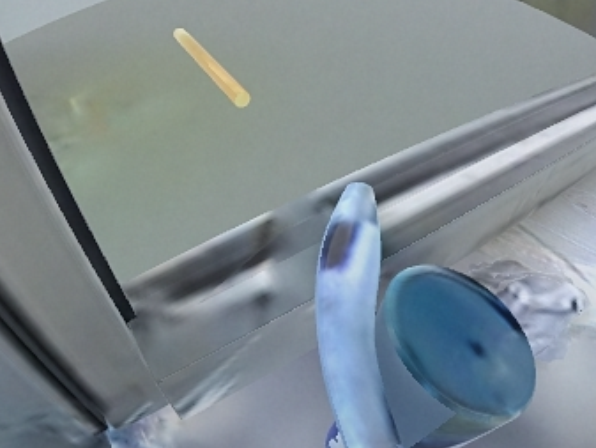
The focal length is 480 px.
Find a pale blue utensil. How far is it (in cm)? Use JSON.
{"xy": [361, 236], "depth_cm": 23.9}
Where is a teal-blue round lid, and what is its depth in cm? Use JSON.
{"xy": [435, 349], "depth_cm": 20.6}
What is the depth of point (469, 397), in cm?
19.4
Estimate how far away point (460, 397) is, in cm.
19.3
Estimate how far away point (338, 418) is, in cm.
19.8
